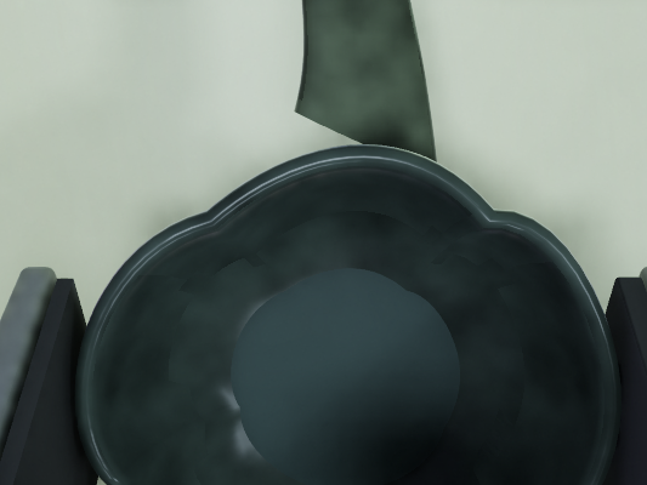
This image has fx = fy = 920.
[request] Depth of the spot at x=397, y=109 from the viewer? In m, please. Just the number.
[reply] 0.114
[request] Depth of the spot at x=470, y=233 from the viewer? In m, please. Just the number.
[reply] 0.113
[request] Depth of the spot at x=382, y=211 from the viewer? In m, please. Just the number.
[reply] 0.120
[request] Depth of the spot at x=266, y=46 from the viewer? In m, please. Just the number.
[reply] 0.171
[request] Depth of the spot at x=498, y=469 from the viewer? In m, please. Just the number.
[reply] 0.126
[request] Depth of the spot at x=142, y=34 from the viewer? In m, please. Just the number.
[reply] 0.171
